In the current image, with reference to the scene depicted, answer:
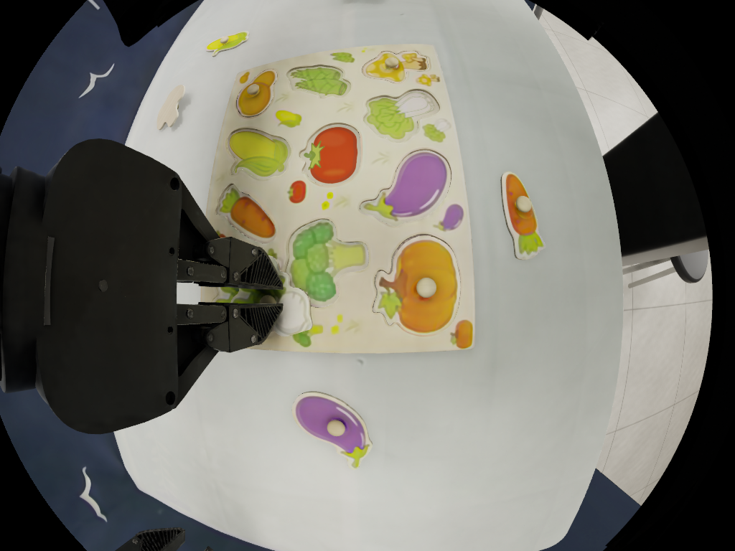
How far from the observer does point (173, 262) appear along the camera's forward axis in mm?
70

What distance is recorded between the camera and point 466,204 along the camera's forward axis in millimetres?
187

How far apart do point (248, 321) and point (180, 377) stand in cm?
6.0

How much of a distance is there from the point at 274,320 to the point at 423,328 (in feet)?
0.337

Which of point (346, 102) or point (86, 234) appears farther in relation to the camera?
point (346, 102)

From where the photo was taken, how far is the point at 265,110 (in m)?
0.215

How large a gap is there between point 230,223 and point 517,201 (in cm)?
23.4

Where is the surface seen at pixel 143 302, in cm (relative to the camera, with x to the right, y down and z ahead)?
(-6.2, 0.7, 5.7)

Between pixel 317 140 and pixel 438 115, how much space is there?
0.105m

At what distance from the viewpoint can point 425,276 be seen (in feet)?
0.610

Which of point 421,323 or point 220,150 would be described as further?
point 220,150

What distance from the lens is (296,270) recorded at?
7.83 inches

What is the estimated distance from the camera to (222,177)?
21.2cm

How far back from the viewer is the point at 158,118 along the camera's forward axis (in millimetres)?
235

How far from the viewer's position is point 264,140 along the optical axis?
0.213 meters

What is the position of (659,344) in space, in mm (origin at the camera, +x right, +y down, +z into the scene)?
(1489, 349, 762)

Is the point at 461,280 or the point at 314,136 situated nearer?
the point at 461,280

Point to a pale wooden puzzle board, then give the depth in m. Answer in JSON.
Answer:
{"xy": [339, 140], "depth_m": 0.205}
